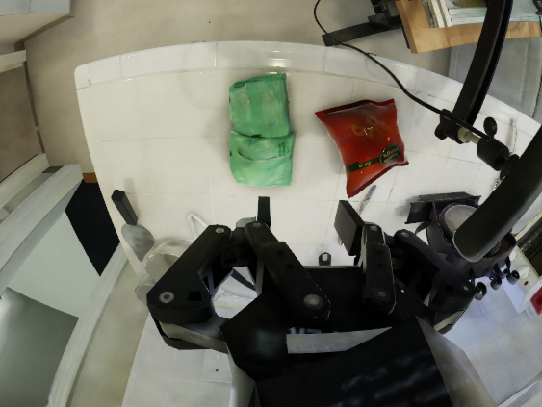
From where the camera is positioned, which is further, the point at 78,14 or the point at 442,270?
the point at 78,14

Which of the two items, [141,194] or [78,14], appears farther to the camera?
[78,14]

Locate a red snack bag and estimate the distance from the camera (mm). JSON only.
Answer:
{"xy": [366, 135], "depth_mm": 293}

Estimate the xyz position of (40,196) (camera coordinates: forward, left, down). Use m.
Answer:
(0.974, 1.365, -0.041)

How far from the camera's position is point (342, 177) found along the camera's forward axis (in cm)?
40.3

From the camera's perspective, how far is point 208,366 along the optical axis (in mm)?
475

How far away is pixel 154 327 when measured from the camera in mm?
544

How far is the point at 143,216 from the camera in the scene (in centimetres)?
44.8

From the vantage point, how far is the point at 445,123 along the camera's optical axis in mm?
215

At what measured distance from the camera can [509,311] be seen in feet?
1.803

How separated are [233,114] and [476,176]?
515 mm

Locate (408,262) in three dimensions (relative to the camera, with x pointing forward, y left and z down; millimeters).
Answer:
(125, -82, 35)

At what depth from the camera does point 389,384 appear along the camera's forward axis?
0.104 ft

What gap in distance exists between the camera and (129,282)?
2.160 ft

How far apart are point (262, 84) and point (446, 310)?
31.6 cm

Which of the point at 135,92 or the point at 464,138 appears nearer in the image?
the point at 464,138

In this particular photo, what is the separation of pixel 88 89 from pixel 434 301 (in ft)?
1.627

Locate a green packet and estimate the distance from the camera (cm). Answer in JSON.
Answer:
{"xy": [251, 141], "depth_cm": 34.8}

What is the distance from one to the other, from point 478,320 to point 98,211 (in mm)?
2342
